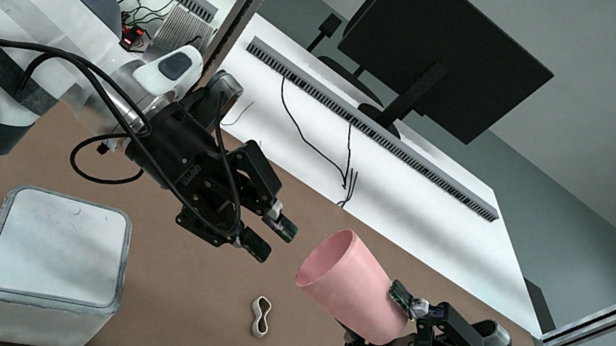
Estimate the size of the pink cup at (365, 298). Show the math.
Real span ≈ 12.2 cm
Edges: (315, 248), (400, 333)
Apparent span = √((400 - 315)² + (333 - 248)²) = 120 px
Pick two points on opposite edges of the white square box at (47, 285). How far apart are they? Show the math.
Real span ≈ 18.0 cm
Edges: (31, 345), (73, 196)
Apparent span = √((73 - 31)² + (345 - 196)²) = 155 px
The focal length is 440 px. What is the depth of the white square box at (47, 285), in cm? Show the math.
Depth = focal length × real span / apparent span = 440 × 18.0 / 155 = 51.1 cm
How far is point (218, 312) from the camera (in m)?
0.721
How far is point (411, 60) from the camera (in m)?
1.444
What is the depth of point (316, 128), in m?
1.322
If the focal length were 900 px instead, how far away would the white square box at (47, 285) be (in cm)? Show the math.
Depth = focal length × real span / apparent span = 900 × 18.0 / 155 = 104.5 cm
